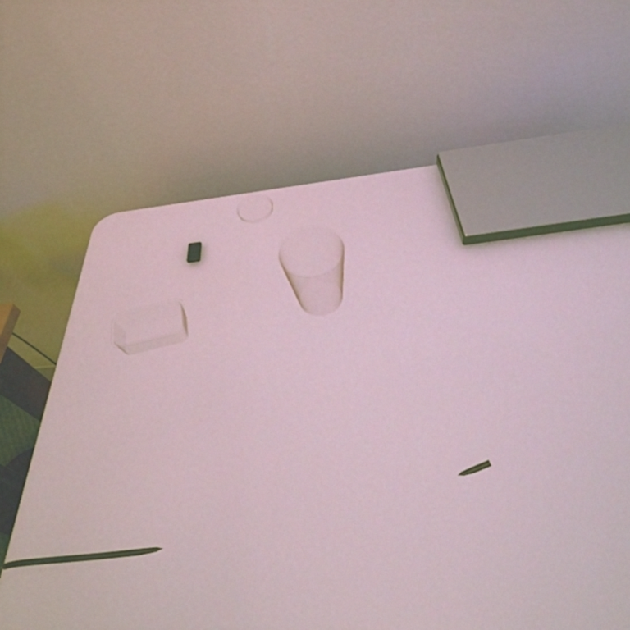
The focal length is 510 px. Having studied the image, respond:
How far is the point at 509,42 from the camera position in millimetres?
728

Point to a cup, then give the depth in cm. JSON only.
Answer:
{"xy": [303, 264], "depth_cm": 63.1}

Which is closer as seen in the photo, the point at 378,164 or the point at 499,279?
the point at 499,279

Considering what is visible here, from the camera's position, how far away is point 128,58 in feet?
2.43

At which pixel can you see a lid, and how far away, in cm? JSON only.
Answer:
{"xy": [255, 212], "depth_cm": 75.2}

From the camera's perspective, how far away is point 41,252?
3.544ft

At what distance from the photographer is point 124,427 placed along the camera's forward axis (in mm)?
579

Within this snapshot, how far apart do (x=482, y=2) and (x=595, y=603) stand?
715mm

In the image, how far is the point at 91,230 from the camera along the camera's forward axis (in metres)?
1.03

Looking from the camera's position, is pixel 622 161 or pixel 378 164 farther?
pixel 378 164

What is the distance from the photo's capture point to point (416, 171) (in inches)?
29.89

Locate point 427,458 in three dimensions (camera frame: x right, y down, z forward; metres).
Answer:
(0.115, 0.146, 0.513)

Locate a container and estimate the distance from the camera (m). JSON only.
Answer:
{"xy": [125, 330], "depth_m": 0.655}

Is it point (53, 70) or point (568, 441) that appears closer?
point (568, 441)

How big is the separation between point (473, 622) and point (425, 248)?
1.393ft

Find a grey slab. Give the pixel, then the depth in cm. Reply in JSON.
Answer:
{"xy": [490, 184], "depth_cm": 69.2}

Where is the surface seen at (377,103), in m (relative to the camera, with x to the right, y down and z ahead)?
(0.100, -0.337, 0.805)

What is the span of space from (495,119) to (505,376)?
48.7 centimetres

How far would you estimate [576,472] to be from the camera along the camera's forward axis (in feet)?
1.60

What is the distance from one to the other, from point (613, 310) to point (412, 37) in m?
0.46

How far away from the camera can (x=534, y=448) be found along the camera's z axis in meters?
0.51
